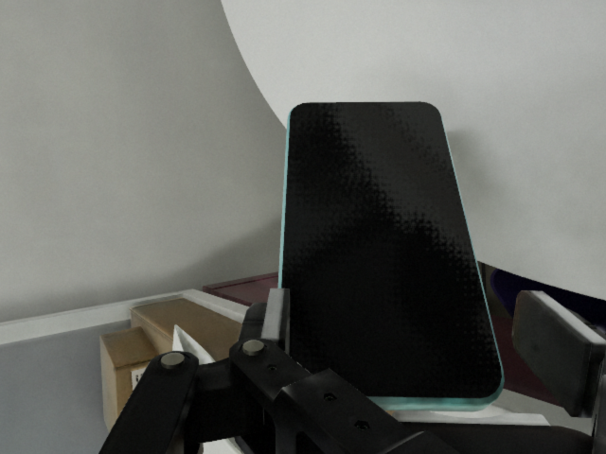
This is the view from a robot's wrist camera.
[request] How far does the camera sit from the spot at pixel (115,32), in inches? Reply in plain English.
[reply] I'd estimate 26.9 inches.
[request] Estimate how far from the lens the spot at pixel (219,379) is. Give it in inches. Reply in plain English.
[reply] Looks like 4.2 inches.
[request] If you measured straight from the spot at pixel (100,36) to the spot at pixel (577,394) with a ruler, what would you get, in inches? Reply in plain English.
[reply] Estimated: 29.1 inches.
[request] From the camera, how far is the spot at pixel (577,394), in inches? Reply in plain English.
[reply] I'd estimate 4.8 inches.
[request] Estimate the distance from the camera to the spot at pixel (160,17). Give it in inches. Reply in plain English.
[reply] Roughly 28.4 inches.
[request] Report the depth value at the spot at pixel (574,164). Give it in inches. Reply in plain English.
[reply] Estimated at 8.3 inches.
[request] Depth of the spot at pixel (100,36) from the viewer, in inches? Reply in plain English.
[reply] Close to 26.5 inches.
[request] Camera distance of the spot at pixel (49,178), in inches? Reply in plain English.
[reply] Close to 25.0 inches.
